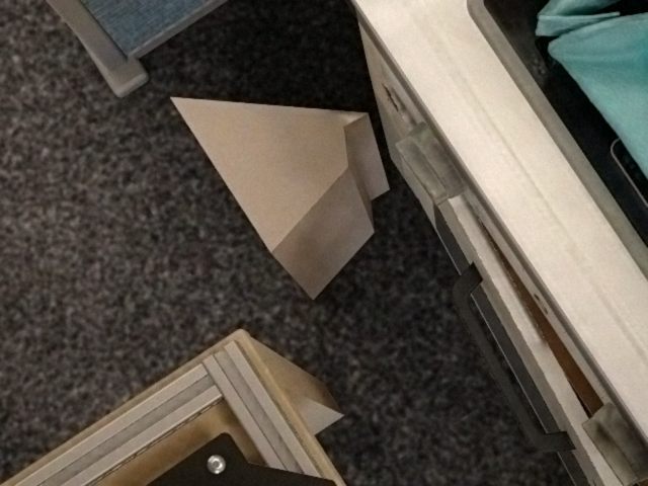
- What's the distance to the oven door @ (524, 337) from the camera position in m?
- Roughly 1.09m from the viewpoint.
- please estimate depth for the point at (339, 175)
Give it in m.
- About 1.21m.
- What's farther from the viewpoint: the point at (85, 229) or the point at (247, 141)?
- The point at (85, 229) lies farther out.
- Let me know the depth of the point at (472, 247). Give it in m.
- I'd say 1.11m.
